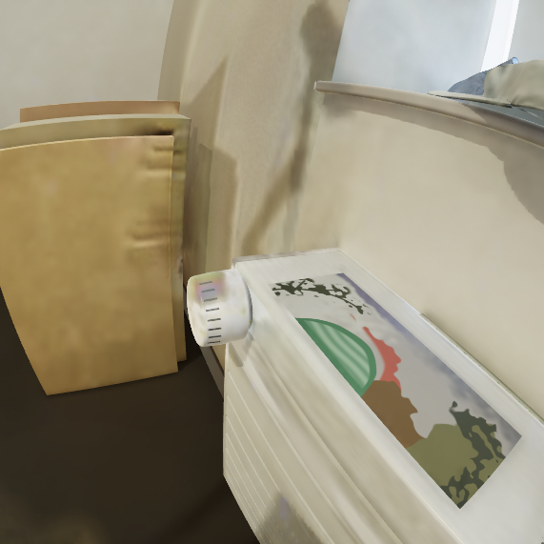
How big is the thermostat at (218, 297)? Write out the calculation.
Real size ≈ 5.7 cm
Opposite edges: (214, 271), (226, 342)
Apparent size = √((226 - 214)² + (342 - 271)²) = 72 px
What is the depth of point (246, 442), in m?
0.326
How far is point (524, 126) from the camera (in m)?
0.149
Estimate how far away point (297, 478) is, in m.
0.225
